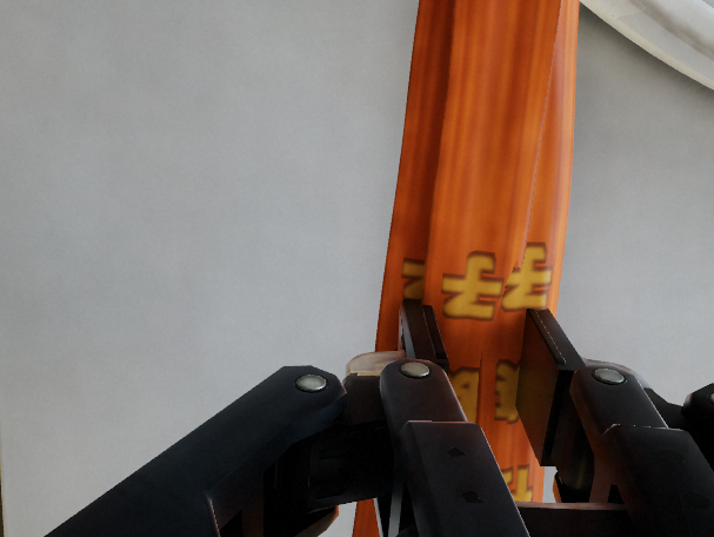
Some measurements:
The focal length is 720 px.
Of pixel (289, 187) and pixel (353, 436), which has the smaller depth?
pixel (353, 436)
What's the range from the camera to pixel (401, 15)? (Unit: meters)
0.201
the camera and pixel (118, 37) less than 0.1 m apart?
No
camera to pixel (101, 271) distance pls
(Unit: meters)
0.220
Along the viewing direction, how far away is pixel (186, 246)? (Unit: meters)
0.218
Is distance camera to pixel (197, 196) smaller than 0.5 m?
Yes
